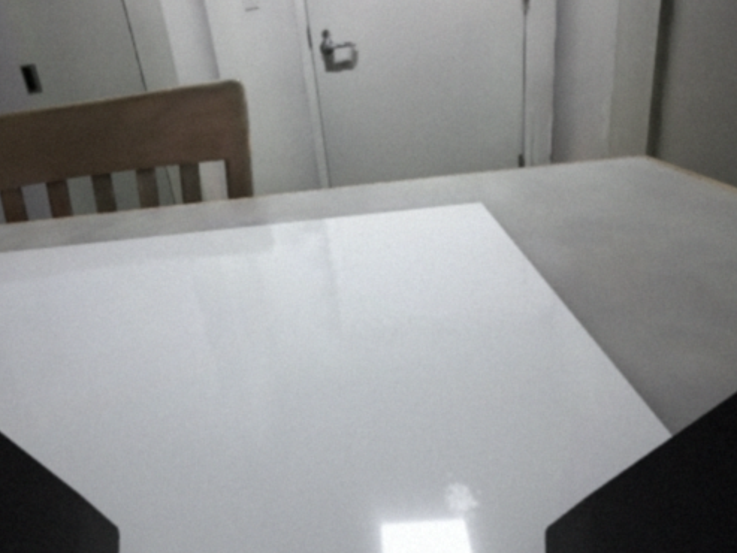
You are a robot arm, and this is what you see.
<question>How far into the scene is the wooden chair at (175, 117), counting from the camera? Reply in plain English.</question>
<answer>0.548 metres or so.</answer>
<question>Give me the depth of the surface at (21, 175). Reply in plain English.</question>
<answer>I'd estimate 0.548 metres.</answer>
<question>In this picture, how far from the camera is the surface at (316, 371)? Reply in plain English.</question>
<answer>It's 0.207 metres away.</answer>
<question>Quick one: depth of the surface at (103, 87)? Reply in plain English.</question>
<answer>Its depth is about 1.543 metres.</answer>
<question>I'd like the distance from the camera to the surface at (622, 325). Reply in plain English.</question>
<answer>About 0.231 metres from the camera.</answer>
